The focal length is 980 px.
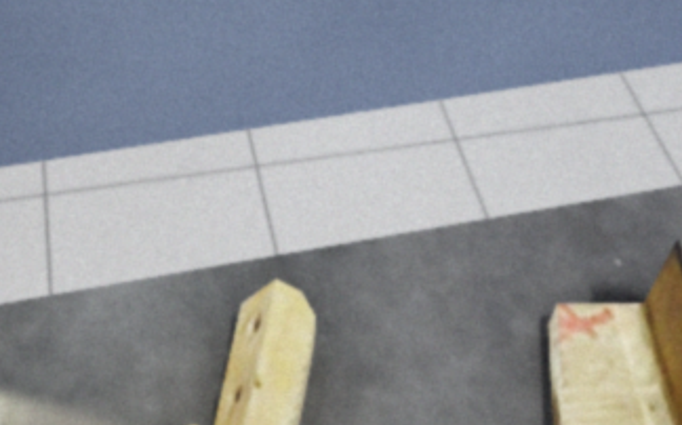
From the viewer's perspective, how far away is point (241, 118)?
4.695 ft

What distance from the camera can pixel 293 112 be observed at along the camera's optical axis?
1450mm

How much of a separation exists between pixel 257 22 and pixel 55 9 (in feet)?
0.866

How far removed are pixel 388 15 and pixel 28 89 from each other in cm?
49.8

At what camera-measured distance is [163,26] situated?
1.255 meters

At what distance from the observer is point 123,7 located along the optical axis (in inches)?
47.77

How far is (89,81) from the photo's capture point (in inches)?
50.96

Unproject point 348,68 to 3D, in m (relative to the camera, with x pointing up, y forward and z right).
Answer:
(0.208, 1.408, 0.010)

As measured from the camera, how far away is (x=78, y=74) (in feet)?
4.202

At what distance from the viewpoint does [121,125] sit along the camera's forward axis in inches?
54.15

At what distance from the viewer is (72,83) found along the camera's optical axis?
50.76 inches

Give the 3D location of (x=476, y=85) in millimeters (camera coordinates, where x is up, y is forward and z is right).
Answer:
(196, 1511, 208)

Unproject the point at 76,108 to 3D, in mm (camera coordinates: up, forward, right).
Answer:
(144, 1327, -365)

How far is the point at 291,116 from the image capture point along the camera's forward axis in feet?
4.779

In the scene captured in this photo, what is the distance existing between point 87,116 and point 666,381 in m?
1.188
